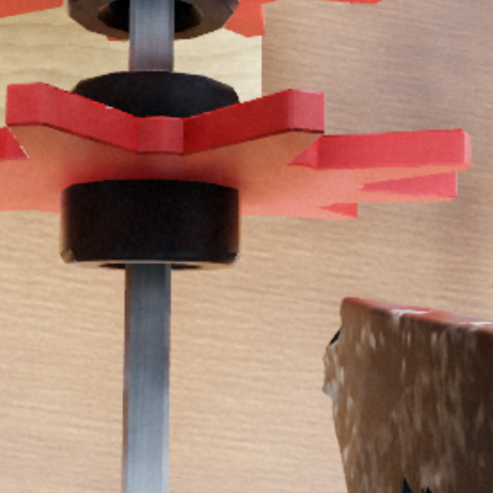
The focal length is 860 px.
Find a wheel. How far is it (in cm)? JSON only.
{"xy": [141, 178], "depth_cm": 10.5}
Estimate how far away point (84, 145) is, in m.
0.09
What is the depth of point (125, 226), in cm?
10.5
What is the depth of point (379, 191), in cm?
11.4
